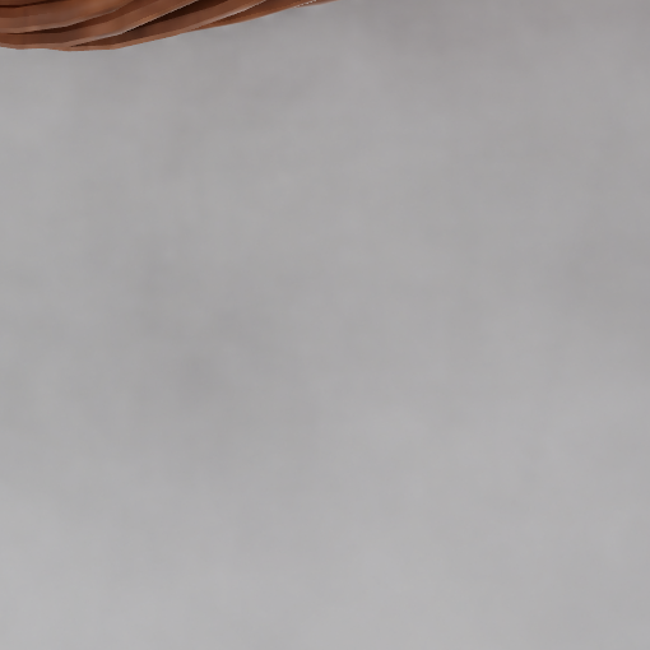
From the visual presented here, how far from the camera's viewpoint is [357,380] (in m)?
0.224

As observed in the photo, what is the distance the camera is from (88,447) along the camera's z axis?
0.732 ft

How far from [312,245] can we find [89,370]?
0.140 ft

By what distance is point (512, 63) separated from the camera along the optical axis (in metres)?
0.216

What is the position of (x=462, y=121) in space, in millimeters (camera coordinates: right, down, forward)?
(22, -33, 217)

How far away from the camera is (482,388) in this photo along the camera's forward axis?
22.5 cm

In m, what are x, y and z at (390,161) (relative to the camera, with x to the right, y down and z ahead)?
(0.011, -0.027, 0.217)

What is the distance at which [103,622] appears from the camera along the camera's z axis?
229mm

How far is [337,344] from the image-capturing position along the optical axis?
0.729 ft

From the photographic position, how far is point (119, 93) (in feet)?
0.698

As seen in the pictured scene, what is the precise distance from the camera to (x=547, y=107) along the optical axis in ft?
0.713

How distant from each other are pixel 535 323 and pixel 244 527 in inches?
2.35

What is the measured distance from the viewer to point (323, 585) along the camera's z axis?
230 mm

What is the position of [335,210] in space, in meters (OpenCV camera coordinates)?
(0.002, -0.019, 0.218)
